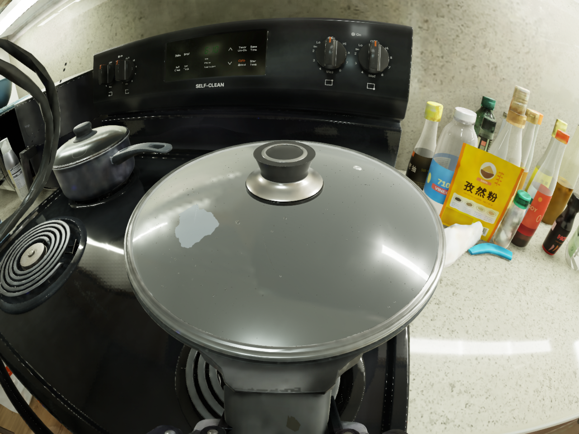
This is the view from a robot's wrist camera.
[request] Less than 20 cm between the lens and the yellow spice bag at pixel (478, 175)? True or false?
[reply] False
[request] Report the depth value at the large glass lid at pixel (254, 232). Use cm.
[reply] 17.1 cm.
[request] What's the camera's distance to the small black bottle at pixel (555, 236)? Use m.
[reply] Close to 0.366 m.
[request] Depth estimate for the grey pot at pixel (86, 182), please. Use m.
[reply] I'd estimate 0.416 m.
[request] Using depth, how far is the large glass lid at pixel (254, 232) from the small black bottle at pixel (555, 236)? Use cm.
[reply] About 59.0 cm apart.
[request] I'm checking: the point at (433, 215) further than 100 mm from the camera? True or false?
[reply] True
